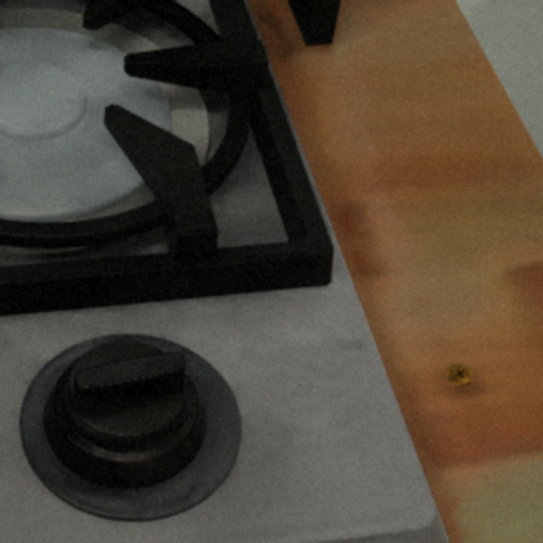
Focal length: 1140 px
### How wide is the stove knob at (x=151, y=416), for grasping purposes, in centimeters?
3.5

